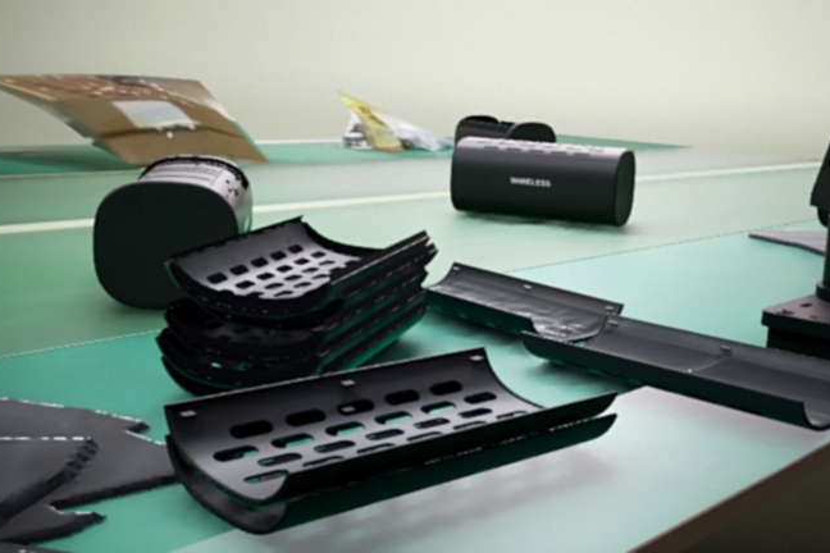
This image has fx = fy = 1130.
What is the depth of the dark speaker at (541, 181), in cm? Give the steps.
Physical size ≈ 22.0 cm
Endpoints: (450, 174), (635, 189)
Size in the image = √((635 - 450)² + (189 - 174)²) = 186 px
Depth = focal length · physical size / size in the image = 1130 · 22.0 / 186 = 133.7 cm
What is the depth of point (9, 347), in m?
0.669
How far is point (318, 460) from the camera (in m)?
0.469
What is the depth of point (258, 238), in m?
0.680
